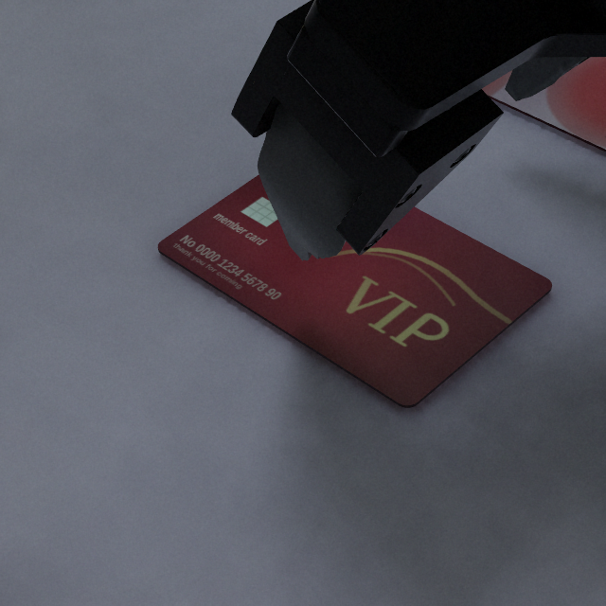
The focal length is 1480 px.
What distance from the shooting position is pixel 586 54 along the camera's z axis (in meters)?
0.258

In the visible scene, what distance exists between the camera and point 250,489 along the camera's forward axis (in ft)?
1.040

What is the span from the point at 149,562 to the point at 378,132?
0.112 metres

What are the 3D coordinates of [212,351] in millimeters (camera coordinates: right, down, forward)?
(-21, 11, 348)

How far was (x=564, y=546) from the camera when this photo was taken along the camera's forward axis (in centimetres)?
30.1

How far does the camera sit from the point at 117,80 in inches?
17.04

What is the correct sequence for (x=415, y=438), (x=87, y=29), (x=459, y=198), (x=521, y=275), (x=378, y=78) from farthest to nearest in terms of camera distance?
1. (x=87, y=29)
2. (x=459, y=198)
3. (x=521, y=275)
4. (x=415, y=438)
5. (x=378, y=78)

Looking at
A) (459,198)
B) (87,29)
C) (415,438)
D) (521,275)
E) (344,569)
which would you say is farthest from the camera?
(87,29)

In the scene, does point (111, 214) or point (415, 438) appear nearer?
point (415, 438)

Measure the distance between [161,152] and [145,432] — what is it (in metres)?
0.103

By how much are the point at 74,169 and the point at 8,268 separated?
4.1 cm

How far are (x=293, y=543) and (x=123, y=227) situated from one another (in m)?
0.113

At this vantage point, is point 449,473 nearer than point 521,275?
Yes

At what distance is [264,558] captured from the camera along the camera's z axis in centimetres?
30.3

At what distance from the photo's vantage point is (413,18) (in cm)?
24.1

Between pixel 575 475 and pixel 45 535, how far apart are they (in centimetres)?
11.3

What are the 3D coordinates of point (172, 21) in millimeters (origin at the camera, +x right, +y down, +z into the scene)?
(-40, -87, 454)

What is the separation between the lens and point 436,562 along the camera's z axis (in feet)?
0.983

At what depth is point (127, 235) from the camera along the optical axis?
0.381 m

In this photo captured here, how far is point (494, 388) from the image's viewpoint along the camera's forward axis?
334 mm

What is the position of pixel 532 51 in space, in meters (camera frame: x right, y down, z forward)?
(0.039, -0.043, 0.251)

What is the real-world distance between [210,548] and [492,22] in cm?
12.5

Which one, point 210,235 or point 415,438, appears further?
point 210,235
